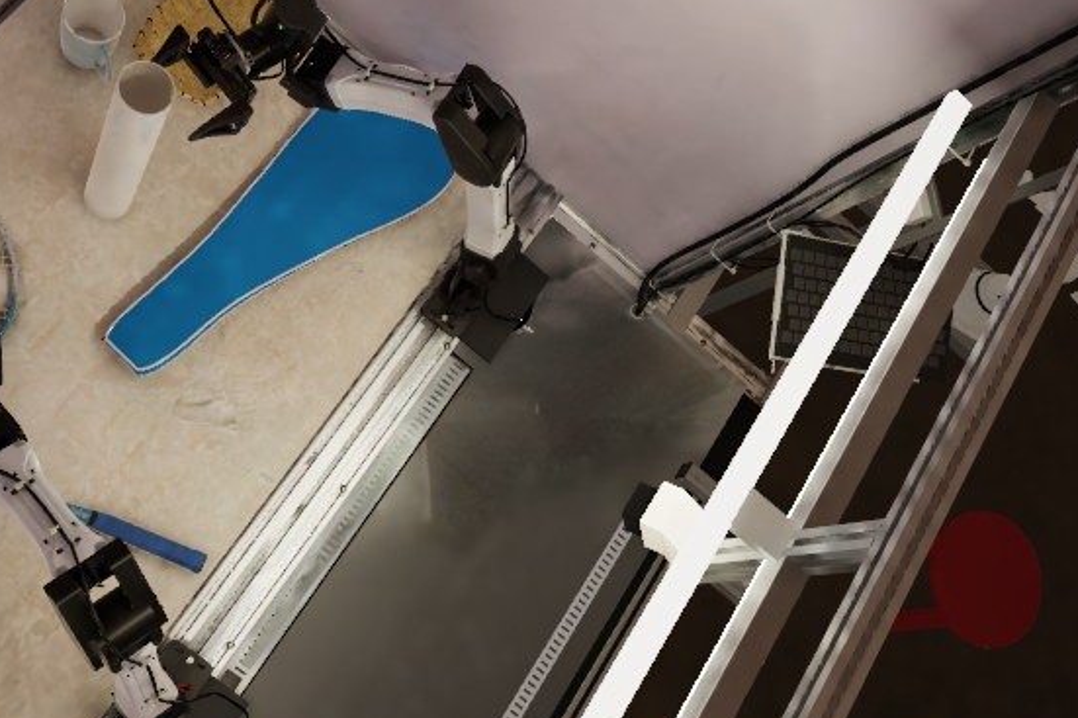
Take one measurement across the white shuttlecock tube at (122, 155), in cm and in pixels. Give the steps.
Real span ≈ 6.3 cm
Edges: (98, 145), (146, 165)
Apparent span = sqrt((146 - 98)^2 + (165 - 145)^2) = 52 px
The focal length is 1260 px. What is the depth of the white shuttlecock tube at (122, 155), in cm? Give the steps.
Distance from the camera = focal length * real span / apparent span = 1260 * 6.3 / 52 = 152.7 cm
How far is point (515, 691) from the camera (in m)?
1.871
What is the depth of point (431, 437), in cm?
189.1
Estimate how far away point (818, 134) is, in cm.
160.7
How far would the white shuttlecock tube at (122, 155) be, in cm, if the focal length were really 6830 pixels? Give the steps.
Distance from the camera = focal length * real span / apparent span = 6830 * 6.3 / 52 = 827.5 cm
